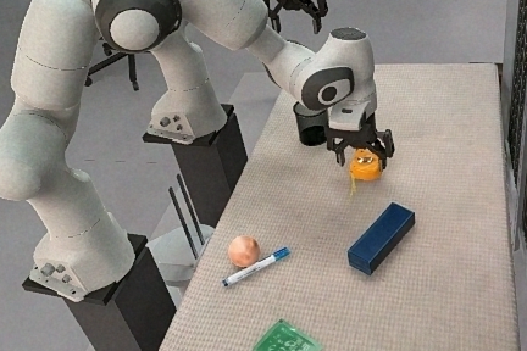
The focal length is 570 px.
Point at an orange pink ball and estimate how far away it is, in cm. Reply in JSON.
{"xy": [247, 249], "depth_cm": 110.4}
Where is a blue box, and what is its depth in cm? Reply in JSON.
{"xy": [399, 219], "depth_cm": 111.5}
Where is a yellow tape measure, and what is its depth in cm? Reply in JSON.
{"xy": [369, 161], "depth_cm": 127.1}
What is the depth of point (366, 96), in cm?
113.2
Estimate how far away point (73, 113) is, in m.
1.000
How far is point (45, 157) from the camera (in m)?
0.933
